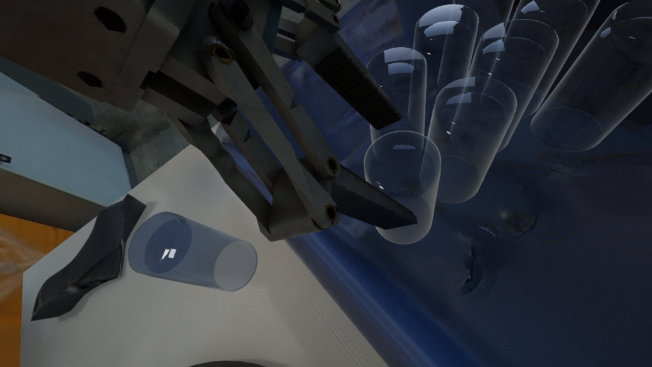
(1) What's the depth to the dark grey cloth located at (106, 246)? (Unit: inches) Roughly is fine. Use a full sentence.
Solution: In camera coordinates, the dark grey cloth located at (106, 246) has a depth of 14 inches.
(2) For this image, determine the depth of point (583, 269). (Unit: inches) Roughly is fine. Use a full sentence.
Solution: From the lens, point (583, 269) is about 9 inches away.
(3) Tell me if point (366, 218) is beyond 3 inches from the camera. Reply YES or NO.
Solution: YES
(4) quick q: point (316, 35) farther from cam than point (206, 88)? Reply YES or NO.
Solution: YES
(5) Can you estimate how far point (255, 18) is from the dark grey cloth located at (106, 246)? (Unit: inches) Roughly is fine. Use a full sentence.
Solution: The real-world distance between the dark grey cloth located at (106, 246) and point (255, 18) is approximately 17 inches.
(6) Looking at this photo, is point (63, 301) farther from the camera than point (255, 18)? Reply YES or NO.
Solution: YES
